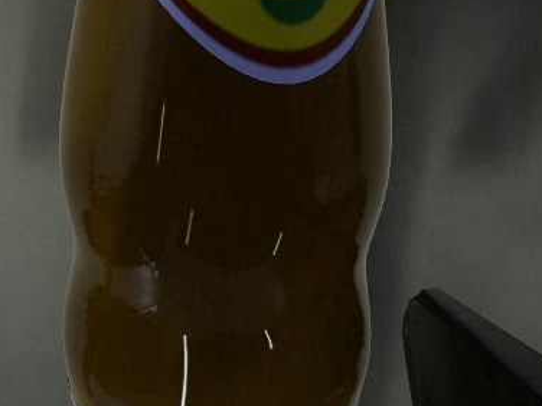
Prompt: Between point 159,66 and point 309,316, which is at greater depth?
Response: Point 309,316

Prompt: Has point 165,121 got more than 4.5 centimetres of space between it and the camera?
Response: Yep

Prompt: Find the distance between point 159,66 and point 163,111. Measure in centimetres.
Response: 0.6 centimetres

Prompt: What's the camera depth reading for point 182,231, in centimetres?
Response: 11.0 centimetres

